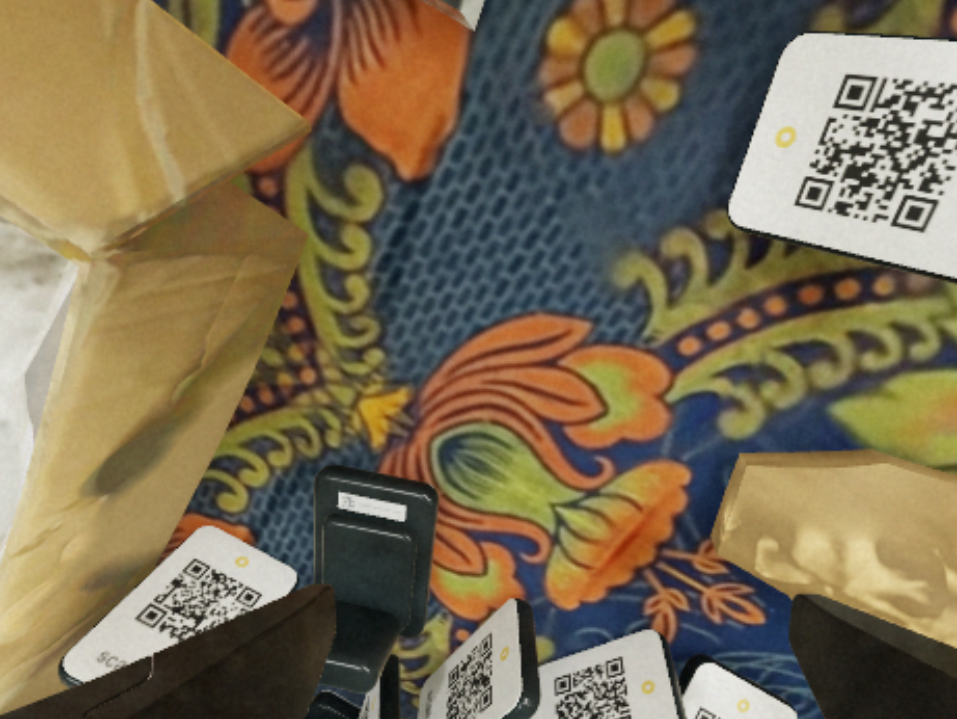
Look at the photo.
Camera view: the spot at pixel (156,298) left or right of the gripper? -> Left, that's it.
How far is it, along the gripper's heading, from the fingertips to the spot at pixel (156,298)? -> 7.1 inches.
